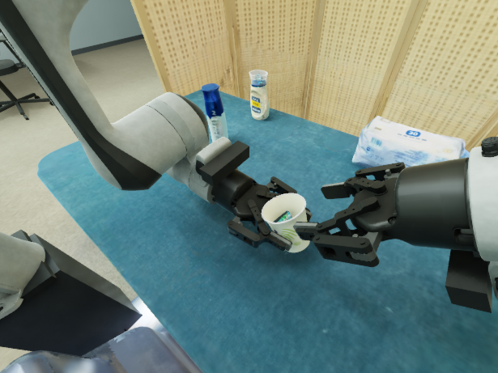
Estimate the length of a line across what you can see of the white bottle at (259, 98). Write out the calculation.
True span ≈ 10.5 cm
Edges: (259, 87), (259, 119)
Apparent span = 119 − 87 = 32 px
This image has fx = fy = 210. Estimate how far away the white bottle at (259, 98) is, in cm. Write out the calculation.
Depth = focal length × true span ÷ apparent span = 210 × 10.5 ÷ 32 = 68.9 cm
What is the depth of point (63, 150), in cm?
66.7
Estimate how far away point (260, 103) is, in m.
0.719
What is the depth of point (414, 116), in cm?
107.6
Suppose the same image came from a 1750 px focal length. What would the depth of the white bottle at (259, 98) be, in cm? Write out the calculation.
Depth = focal length × true span ÷ apparent span = 1750 × 10.5 ÷ 32 = 574.2 cm
